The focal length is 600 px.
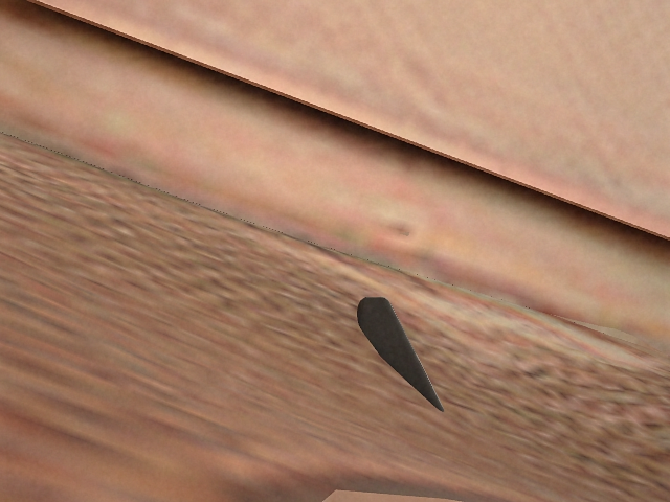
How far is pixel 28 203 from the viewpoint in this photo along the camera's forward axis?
80 millimetres

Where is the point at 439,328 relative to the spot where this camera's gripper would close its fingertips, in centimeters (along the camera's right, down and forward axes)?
(1.2, 0.2, 0.1)

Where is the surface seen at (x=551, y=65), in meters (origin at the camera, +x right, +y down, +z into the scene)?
(0.043, -0.037, 0.121)

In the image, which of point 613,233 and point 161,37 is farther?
point 613,233

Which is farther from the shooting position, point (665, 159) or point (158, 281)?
point (665, 159)

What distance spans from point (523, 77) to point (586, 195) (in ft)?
0.09

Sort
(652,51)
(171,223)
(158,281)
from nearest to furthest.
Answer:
(158,281), (171,223), (652,51)

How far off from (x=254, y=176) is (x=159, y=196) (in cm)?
1.9

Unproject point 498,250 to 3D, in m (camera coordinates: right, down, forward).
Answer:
(0.038, 0.000, 0.138)

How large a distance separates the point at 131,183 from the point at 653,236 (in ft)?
0.40

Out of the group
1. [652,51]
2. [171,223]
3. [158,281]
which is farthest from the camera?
[652,51]

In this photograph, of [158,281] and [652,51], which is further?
[652,51]

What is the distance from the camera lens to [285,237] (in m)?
0.12

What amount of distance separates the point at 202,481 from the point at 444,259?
11.4cm

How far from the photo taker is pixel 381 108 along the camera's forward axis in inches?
4.48

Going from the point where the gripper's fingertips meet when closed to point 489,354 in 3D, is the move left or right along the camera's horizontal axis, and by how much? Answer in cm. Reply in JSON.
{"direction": "right", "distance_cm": 2.1}

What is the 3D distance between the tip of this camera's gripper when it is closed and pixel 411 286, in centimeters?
1.9

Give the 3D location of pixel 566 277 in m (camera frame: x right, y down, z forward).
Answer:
(0.055, 0.006, 0.144)

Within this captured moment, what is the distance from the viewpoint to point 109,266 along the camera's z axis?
0.236ft

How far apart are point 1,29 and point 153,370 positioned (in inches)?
3.65

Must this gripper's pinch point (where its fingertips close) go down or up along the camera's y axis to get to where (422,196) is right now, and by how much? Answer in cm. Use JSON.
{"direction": "up", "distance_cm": 2.4}

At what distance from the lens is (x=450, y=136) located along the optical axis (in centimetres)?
11.7

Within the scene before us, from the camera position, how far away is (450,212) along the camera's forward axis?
0.440ft

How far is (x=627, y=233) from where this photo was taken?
0.14 meters

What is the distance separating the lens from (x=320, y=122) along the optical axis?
0.400 ft

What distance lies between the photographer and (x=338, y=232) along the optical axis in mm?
128
